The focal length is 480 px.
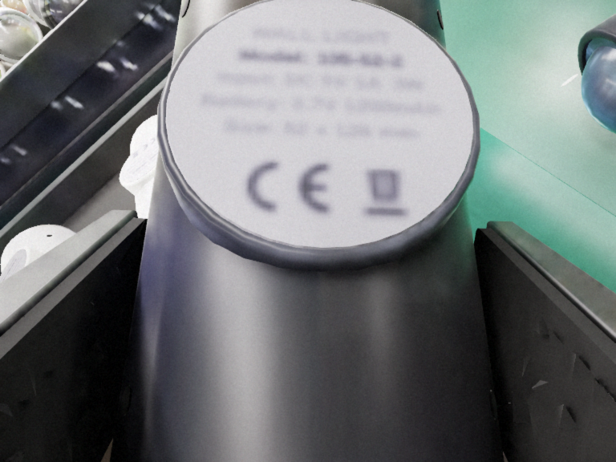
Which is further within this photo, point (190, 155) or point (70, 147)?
point (70, 147)

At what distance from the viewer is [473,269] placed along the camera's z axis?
0.06 meters

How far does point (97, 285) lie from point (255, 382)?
0.079 ft

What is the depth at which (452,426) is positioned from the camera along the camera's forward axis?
1.87 inches

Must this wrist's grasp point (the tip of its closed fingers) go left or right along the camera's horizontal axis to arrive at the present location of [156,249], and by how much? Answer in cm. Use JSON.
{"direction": "left", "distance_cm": 1.9}

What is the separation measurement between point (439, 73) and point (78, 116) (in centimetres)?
44.4

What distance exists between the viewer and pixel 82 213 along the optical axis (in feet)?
1.32

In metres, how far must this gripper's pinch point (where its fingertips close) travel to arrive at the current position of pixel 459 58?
0.23

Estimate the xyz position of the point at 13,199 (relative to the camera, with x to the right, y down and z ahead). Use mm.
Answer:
(-268, -29, 439)

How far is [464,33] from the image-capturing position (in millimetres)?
278

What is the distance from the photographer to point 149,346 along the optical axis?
0.05 metres

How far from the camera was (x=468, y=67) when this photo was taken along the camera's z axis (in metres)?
0.26

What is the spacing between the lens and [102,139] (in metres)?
0.40

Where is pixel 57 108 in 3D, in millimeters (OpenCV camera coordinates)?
(-219, -107, 422)

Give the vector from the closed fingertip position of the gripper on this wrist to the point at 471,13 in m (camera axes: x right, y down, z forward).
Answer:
(0.096, -0.138, 0.206)

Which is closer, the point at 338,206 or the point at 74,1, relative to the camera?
the point at 338,206

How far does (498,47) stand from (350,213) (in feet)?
0.81

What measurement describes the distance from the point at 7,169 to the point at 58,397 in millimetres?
461

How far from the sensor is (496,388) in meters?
0.07

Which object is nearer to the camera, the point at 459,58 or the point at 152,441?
the point at 152,441

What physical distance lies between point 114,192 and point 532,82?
0.31 m

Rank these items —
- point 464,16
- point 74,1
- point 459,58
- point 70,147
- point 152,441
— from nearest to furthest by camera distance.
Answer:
point 152,441
point 459,58
point 464,16
point 74,1
point 70,147

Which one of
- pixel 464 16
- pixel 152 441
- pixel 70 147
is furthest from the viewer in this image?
pixel 70 147

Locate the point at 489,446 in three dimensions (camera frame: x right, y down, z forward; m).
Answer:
(0.019, 0.023, 0.051)

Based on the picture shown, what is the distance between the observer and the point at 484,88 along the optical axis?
242 mm

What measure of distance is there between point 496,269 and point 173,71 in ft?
0.16

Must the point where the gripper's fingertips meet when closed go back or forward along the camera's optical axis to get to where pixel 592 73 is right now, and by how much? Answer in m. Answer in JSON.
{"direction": "forward", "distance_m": 0.084}
